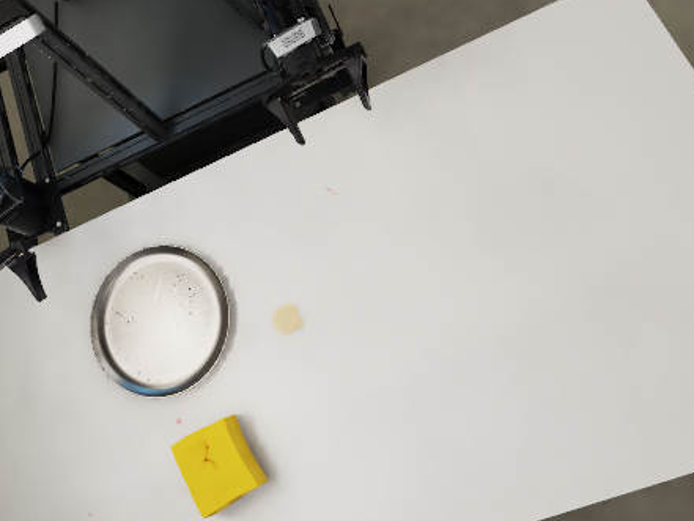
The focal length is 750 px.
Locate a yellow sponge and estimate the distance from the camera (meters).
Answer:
[219,476], 1.165 meters

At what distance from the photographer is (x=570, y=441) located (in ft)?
3.785

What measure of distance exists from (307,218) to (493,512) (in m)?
0.514

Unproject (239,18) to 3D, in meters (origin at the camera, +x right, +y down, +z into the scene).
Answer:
(-0.203, -0.461, 1.390)

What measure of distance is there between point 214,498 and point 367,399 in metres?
0.277

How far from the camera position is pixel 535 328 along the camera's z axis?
1188 millimetres

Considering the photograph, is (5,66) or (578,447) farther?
(5,66)

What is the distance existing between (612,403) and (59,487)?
88.3cm

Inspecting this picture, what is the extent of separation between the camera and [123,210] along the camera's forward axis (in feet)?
4.421

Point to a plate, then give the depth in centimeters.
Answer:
(150, 318), 129.6 centimeters

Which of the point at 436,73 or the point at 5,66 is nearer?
the point at 436,73

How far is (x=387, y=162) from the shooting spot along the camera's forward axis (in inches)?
50.17

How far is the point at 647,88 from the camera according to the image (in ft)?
4.017

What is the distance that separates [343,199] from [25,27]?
23.35 inches

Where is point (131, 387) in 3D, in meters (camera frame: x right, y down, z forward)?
(-0.370, 0.218, 1.270)

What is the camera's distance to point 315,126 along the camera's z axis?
1309mm

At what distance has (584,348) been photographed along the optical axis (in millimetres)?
1172

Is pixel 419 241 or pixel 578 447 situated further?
pixel 419 241

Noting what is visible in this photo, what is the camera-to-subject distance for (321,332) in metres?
1.241
